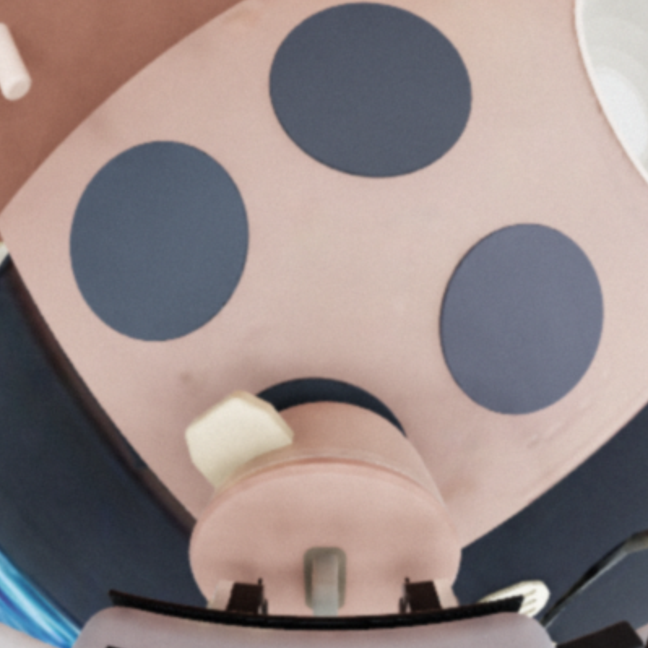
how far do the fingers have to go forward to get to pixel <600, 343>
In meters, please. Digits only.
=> 0.091
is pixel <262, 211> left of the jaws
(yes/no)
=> yes
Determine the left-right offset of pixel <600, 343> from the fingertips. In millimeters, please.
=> right by 154
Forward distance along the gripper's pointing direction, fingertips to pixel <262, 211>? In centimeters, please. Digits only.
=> 9.1
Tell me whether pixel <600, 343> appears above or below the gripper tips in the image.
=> above
